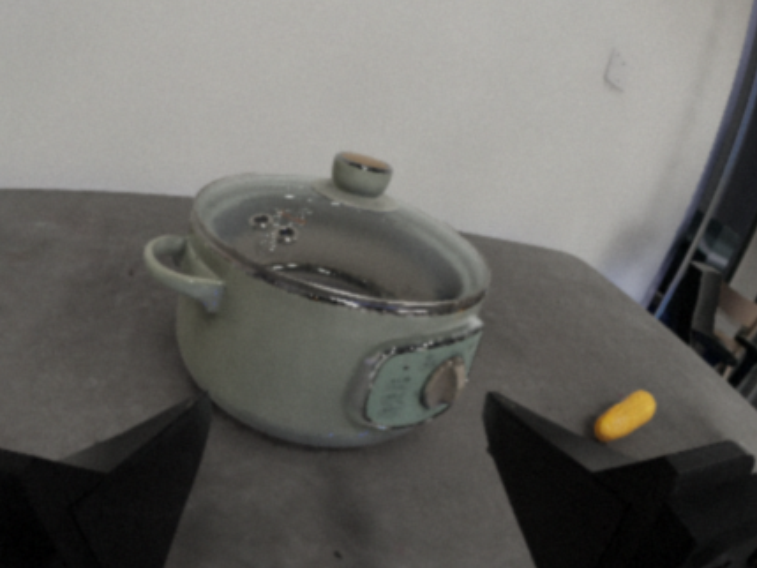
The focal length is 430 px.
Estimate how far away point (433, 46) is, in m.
0.661
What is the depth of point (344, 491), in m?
0.283
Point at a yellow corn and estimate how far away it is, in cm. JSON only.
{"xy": [613, 420], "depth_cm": 38.1}
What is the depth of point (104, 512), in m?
0.071
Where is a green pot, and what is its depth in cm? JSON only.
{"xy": [311, 380], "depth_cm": 25.3}
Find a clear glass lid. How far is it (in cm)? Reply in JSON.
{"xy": [410, 253], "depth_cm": 27.1}
